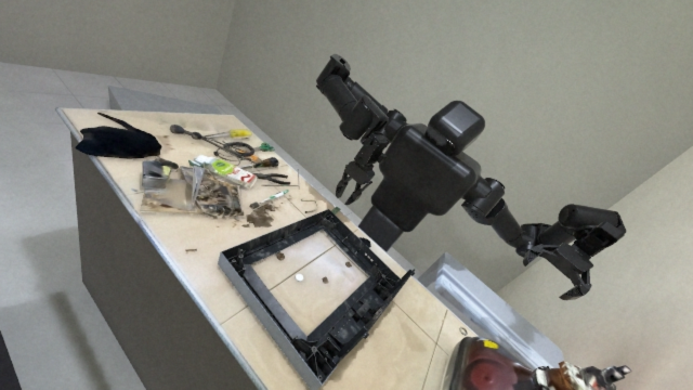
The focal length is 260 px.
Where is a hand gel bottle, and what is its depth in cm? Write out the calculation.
Location: (214, 164)
Opposite edges: (205, 160), (254, 182)
Span in the image = sqrt((254 - 205)^2 + (182 - 160)^2) = 54 px
Real span: about 16.0 cm
Depth = focal length * real span / span in the image = 260 * 16.0 / 54 = 77.0 cm
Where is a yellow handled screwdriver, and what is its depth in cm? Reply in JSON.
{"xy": [236, 133], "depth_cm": 100.5}
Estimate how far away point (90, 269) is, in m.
1.002
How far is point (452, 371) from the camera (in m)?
0.607
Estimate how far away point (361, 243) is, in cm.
83.3
